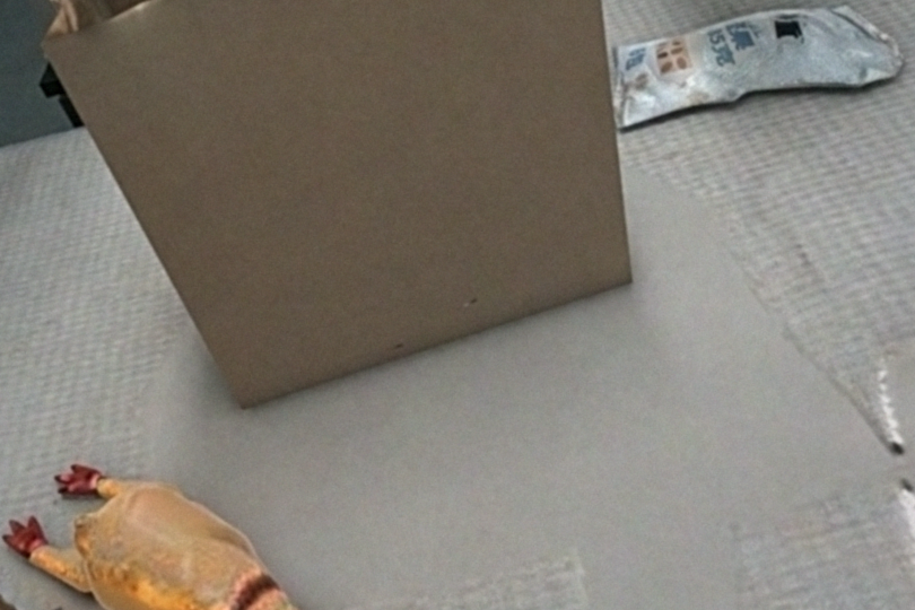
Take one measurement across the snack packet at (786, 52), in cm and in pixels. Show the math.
Real span ≈ 19.7 cm
Endpoints: (619, 81), (888, 35)
Span in the image = sqrt((888 - 619)^2 + (81 - 35)^2) = 273 px
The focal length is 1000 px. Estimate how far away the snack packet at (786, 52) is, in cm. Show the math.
Depth = focal length * real span / span in the image = 1000 * 19.7 / 273 = 72.2 cm
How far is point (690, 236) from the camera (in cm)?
65.4
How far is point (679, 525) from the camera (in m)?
0.506
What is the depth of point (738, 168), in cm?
69.0
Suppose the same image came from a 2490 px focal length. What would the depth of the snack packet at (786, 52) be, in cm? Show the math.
Depth = focal length * real span / span in the image = 2490 * 19.7 / 273 = 179.7 cm
